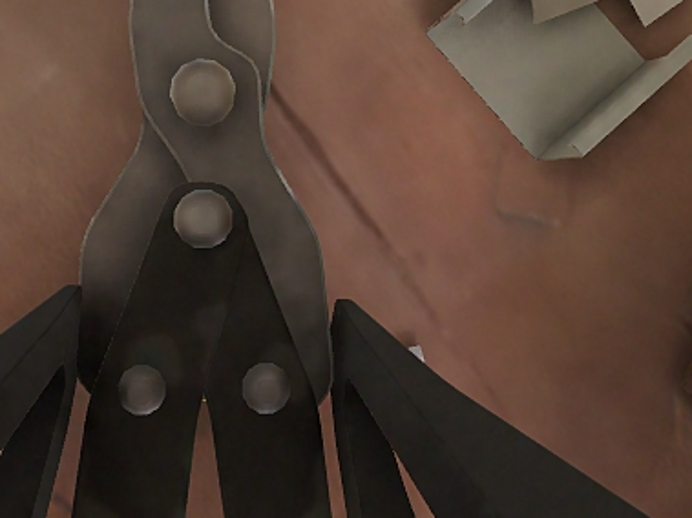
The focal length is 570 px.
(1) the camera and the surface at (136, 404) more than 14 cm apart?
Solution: no
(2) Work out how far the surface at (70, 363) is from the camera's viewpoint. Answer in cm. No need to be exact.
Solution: It's 10 cm away.
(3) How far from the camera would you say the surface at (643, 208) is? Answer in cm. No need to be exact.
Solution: 19 cm from the camera.
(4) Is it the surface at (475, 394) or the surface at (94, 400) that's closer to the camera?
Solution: The closer one is the surface at (94, 400).
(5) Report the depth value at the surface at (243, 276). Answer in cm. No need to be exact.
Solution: 11 cm.
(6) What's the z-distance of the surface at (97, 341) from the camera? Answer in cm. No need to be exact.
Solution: Maybe 11 cm.
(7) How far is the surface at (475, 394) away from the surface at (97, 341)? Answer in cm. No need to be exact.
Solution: approx 11 cm
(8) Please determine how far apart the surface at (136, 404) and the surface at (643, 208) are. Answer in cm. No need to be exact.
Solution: Around 15 cm, point to point.
